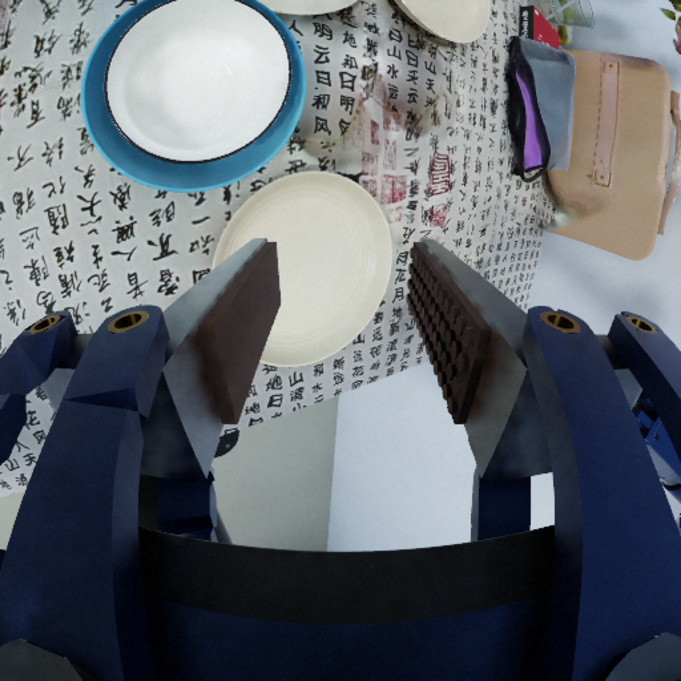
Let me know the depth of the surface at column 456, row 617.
The depth is 14 millimetres.
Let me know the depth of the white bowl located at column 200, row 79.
The depth is 173 millimetres.
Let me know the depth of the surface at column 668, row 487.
The depth is 179 millimetres.
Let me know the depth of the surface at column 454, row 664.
The depth is 12 millimetres.
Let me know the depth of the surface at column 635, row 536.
The depth is 12 millimetres.
